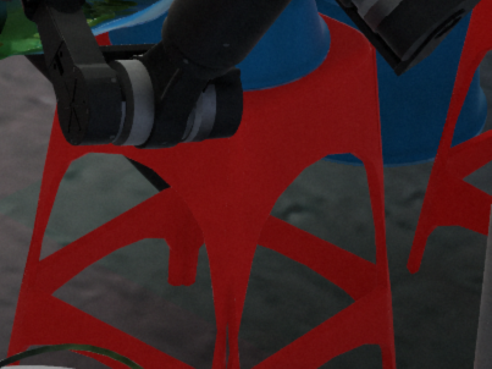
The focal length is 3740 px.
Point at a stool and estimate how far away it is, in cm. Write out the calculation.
Position in the image: (271, 133)
Opposite edges: (40, 190), (384, 190)
Span in pixels = 384 - 40 = 344 px
True span ≈ 38.6 cm
Distance from the camera = focal length × true span / span in pixels = 3740 × 38.6 / 344 = 419.7 cm
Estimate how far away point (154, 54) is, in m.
3.386
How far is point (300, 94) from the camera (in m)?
4.022
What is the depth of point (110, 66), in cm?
342.3
